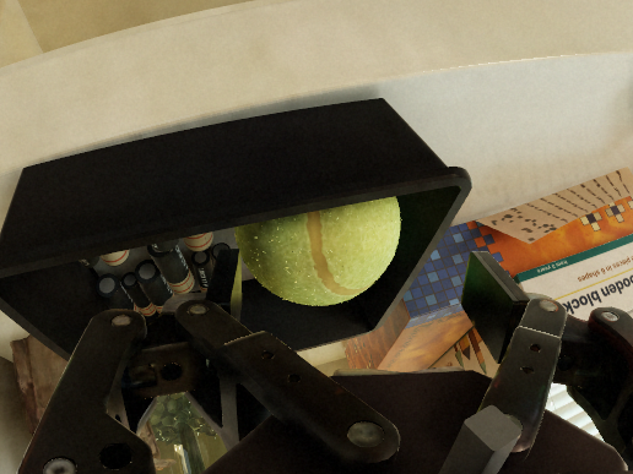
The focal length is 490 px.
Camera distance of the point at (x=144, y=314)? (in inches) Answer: approximately 10.8 inches
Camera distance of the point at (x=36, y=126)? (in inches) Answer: approximately 6.5 inches
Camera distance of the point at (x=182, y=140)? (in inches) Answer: approximately 6.5 inches
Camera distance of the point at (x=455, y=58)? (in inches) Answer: approximately 7.5 inches
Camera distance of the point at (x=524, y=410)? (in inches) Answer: approximately 3.1 inches
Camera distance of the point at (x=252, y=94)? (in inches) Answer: approximately 6.9 inches
